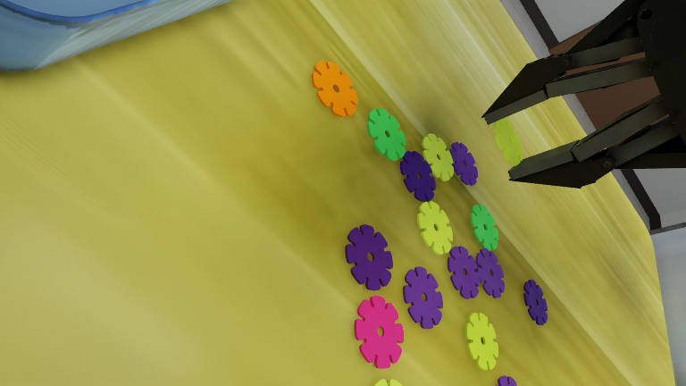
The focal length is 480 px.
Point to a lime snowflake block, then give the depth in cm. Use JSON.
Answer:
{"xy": [511, 154], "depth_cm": 29.6}

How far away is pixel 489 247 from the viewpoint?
32.2cm

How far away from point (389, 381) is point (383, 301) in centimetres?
3.6

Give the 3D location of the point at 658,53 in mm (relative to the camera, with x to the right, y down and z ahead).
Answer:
(144, -64, 220)

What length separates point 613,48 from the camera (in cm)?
24.4

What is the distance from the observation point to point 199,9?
19.9cm

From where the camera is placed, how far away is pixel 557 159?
0.272 meters

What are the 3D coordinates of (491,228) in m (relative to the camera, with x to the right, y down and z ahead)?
(0.103, 0.024, 0.334)

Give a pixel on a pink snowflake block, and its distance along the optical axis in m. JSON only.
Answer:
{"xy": [372, 346], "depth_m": 0.215}

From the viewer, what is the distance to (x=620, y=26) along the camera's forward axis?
0.241 m

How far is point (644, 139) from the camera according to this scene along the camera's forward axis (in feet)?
0.815

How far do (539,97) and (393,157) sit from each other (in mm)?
87

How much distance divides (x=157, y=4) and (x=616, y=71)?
21.6 cm

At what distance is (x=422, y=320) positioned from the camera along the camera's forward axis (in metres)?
0.247

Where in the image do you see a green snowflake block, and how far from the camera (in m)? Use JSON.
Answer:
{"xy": [376, 118], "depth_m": 0.277}

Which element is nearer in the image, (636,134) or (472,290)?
(636,134)

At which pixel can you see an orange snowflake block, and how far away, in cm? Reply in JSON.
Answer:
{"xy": [330, 74], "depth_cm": 26.0}

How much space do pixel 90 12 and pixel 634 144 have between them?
25.8 cm

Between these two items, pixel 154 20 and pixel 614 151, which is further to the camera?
pixel 614 151

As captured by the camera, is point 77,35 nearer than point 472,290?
Yes

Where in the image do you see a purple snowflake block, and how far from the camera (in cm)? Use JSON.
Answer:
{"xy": [363, 244], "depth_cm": 23.4}

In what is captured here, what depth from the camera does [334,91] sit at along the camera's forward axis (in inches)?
10.12
